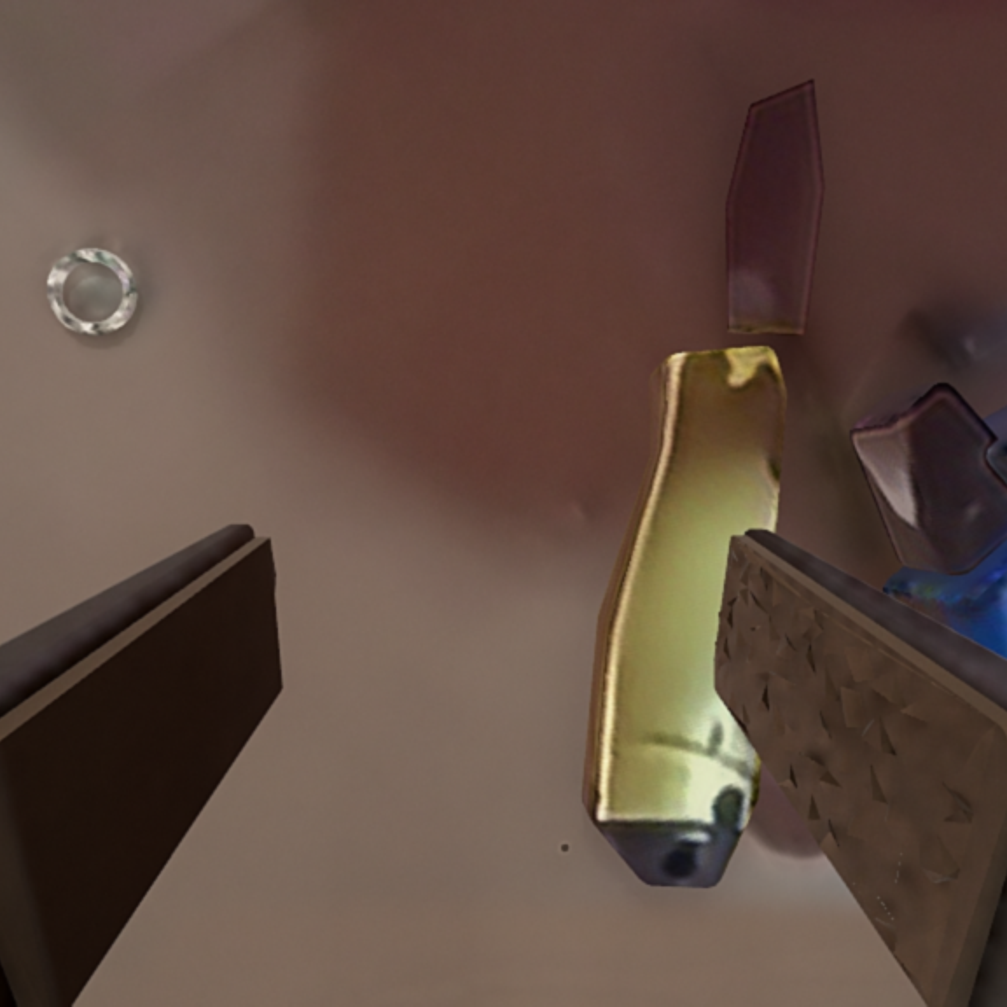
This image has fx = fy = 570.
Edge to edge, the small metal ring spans 2.2 cm.
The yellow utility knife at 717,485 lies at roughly 14.2 cm from the camera.
